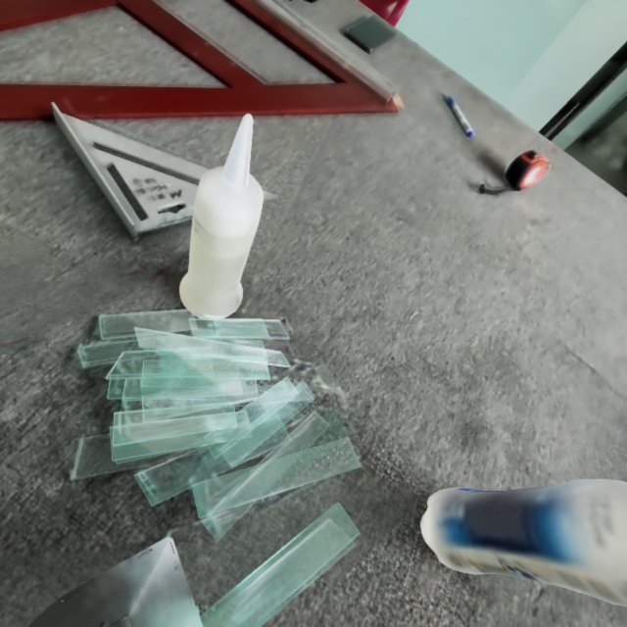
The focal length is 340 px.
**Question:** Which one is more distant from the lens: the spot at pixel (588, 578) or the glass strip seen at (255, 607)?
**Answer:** The glass strip seen at (255, 607).

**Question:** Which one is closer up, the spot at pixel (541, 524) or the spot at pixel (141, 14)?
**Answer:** The spot at pixel (541, 524).

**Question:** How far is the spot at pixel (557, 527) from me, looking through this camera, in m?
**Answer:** Approximately 0.194 metres.

